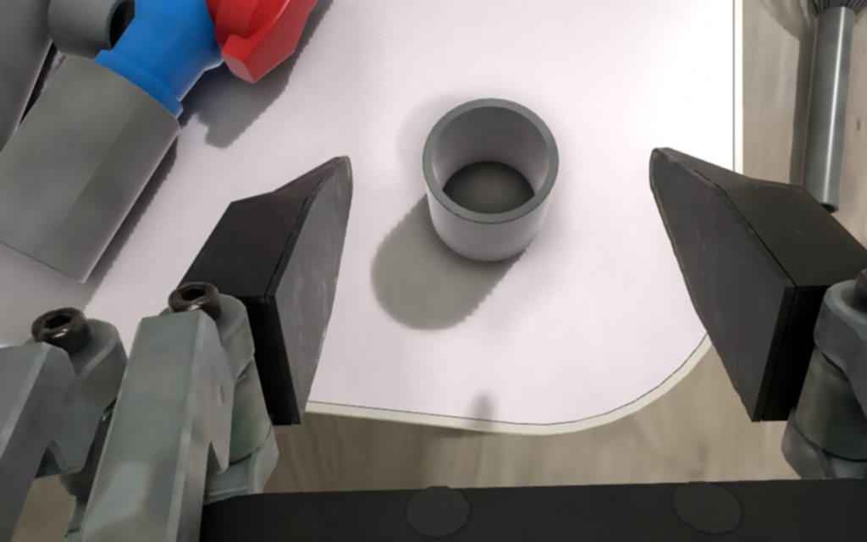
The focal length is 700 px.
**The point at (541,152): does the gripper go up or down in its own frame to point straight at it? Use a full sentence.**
For pointing at the point at (541,152), the required vertical shift in the gripper frame is down.

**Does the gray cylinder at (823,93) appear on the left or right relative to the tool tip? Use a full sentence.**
Measured against the claw, the gray cylinder at (823,93) lies right.

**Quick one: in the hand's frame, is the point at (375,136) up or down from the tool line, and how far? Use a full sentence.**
In the tool frame, the vertical correction needed to align with the point at (375,136) is 21 millimetres down.

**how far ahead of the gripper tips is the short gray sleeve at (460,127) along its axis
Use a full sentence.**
The axial distance from the jaws to the short gray sleeve at (460,127) is 44 millimetres.

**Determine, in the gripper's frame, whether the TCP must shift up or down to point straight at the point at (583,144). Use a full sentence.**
For pointing at the point at (583,144), the required vertical shift in the gripper's own frame is down.

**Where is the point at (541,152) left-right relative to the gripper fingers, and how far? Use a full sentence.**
The left-right offset of the point at (541,152) with respect to the end effector is 13 millimetres to the right.

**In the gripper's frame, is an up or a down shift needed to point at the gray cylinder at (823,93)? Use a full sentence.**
In the gripper frame, the vertical direction toward the gray cylinder at (823,93) is down.

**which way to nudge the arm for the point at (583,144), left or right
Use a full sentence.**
Compared with the jaws, the point at (583,144) is off to the right.

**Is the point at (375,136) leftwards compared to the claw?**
Yes

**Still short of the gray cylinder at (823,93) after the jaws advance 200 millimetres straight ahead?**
Yes

